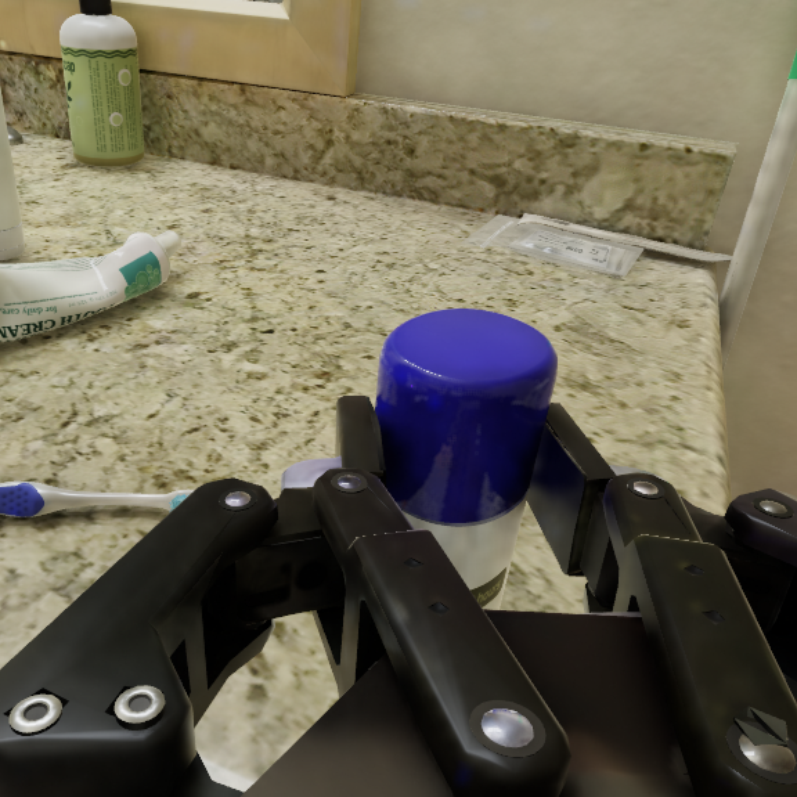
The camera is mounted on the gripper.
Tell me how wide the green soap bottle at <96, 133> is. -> ~65 mm
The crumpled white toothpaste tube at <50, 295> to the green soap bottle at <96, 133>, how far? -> ~343 mm
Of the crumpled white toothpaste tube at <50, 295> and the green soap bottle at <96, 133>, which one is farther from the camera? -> the green soap bottle
